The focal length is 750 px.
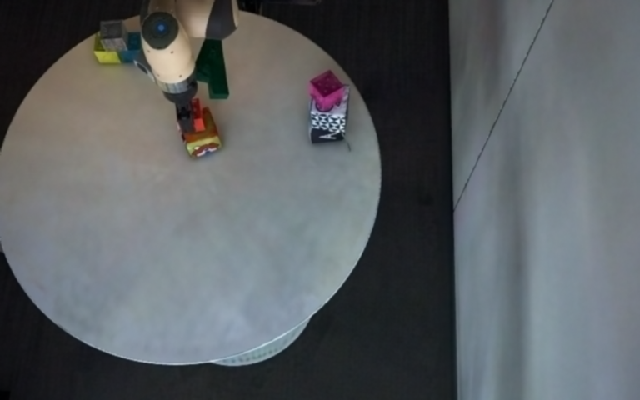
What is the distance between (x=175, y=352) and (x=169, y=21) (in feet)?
2.325

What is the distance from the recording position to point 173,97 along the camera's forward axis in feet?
5.084

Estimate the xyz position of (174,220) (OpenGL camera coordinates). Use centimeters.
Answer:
(-33.7, -4.7, -173.8)

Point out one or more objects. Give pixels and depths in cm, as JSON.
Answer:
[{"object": "picture cube", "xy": [197, 144], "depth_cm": 173.0}, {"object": "patterned cube", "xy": [331, 118], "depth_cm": 167.0}, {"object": "magenta block", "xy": [324, 97], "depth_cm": 160.8}, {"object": "gray block", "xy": [117, 36], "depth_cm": 178.8}]

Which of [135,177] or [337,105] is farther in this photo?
[135,177]

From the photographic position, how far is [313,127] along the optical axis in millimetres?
1730

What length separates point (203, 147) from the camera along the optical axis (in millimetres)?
1753

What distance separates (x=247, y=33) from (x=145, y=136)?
1.228ft

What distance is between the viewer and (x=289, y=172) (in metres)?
1.778

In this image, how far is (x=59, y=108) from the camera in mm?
1840

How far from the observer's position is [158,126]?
5.980 ft

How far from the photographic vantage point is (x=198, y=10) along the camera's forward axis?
142.7 centimetres

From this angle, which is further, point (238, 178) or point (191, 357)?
point (238, 178)

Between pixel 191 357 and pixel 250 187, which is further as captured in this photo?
pixel 250 187

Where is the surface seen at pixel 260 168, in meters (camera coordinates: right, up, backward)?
(-0.142, 0.074, -1.782)

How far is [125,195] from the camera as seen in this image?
1.760 metres

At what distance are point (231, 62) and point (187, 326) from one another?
67.1 cm

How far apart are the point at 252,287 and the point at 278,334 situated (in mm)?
122
